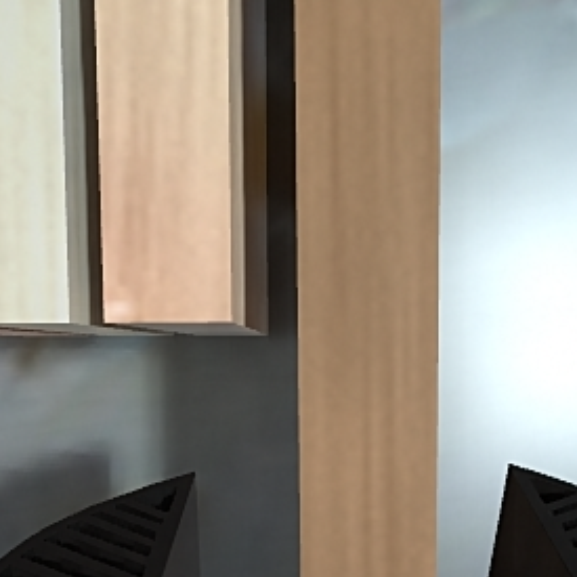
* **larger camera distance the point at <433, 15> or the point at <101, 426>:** The point at <101, 426>
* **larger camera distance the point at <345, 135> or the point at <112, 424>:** The point at <112, 424>
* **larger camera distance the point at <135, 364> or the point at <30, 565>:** The point at <135, 364>
